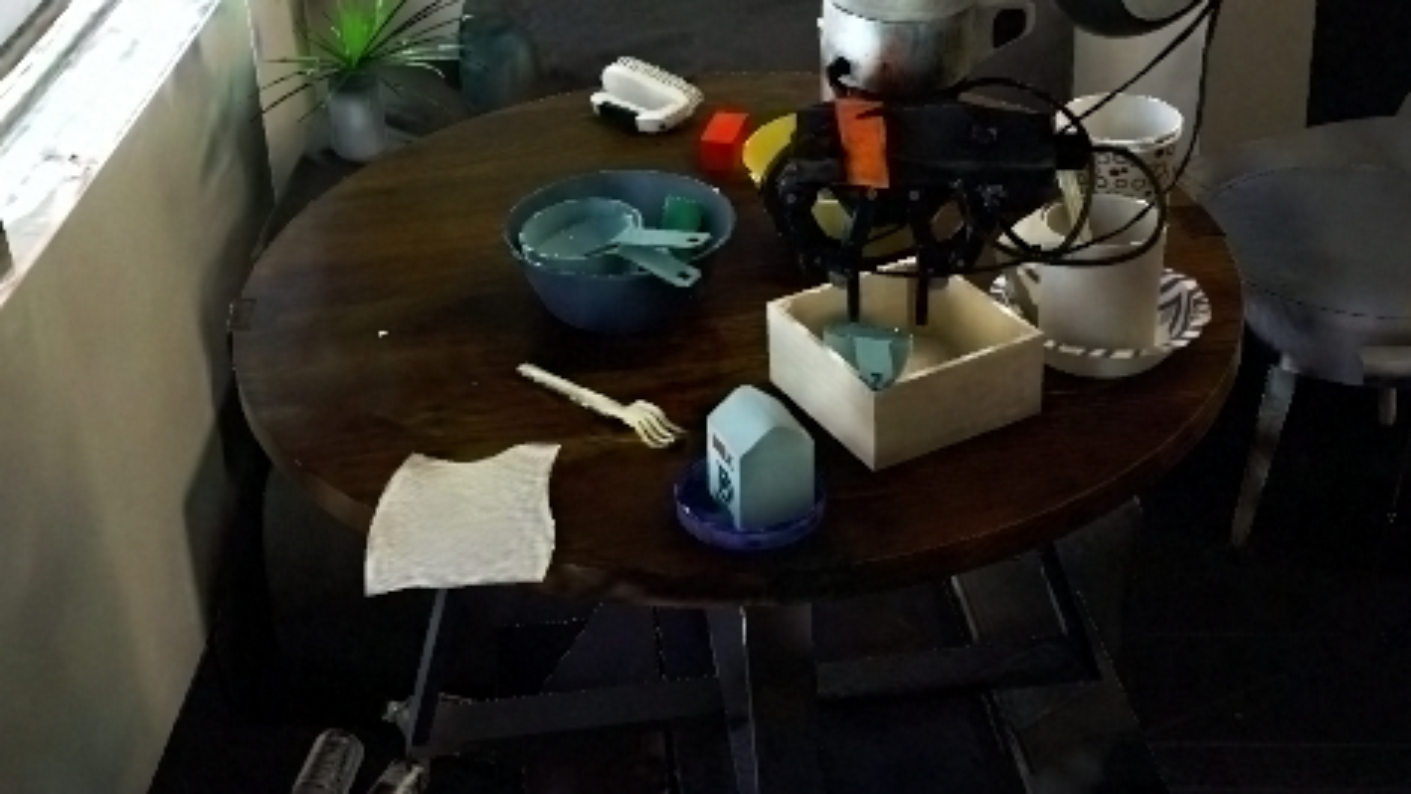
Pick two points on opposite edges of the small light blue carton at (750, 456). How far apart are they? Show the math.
Real size ≈ 6.9 cm
Edge pixels: (707, 456), (814, 456)
Apparent size = 814 - 707 = 107 px
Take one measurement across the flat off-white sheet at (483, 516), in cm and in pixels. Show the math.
Real size ≈ 11.6 cm
Edge pixels: (370, 527), (551, 511)
Apparent size = √((551 - 370)² + (527 - 511)²) = 182 px
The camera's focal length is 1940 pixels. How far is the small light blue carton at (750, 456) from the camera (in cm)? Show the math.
Depth = focal length × real size / apparent size = 1940 × 6.9 / 107 = 125.1 cm
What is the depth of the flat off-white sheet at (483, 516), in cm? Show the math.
Depth = focal length × real size / apparent size = 1940 × 11.6 / 182 = 123.6 cm
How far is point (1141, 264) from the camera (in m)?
1.286
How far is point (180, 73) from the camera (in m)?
2.579
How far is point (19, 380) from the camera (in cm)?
199.9
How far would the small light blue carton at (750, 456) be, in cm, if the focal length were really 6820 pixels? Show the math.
Depth = focal length × real size / apparent size = 6820 × 6.9 / 107 = 439.8 cm
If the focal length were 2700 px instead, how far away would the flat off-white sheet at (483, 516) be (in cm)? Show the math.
Depth = focal length × real size / apparent size = 2700 × 11.6 / 182 = 172.1 cm
